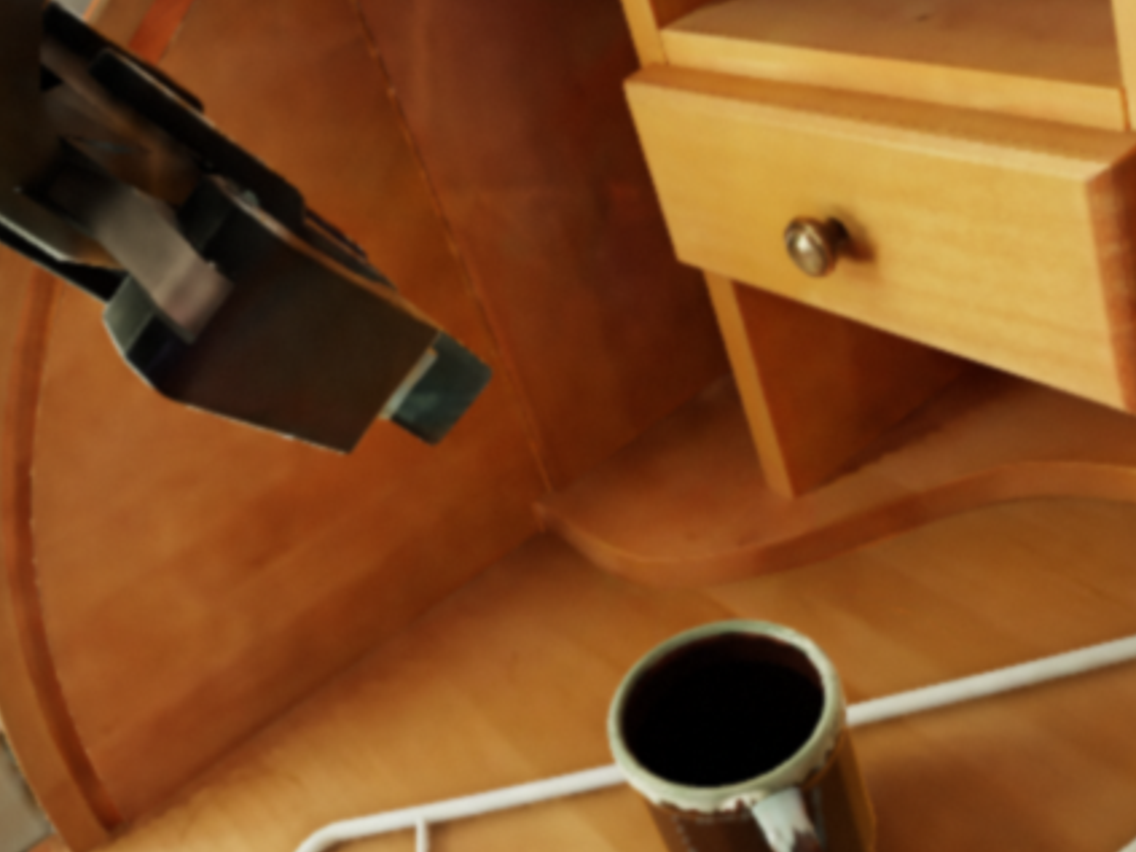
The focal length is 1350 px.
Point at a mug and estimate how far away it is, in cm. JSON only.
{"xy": [755, 751], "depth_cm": 48.6}
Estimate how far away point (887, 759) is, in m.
0.50
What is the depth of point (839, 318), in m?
0.60
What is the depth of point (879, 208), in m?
0.42
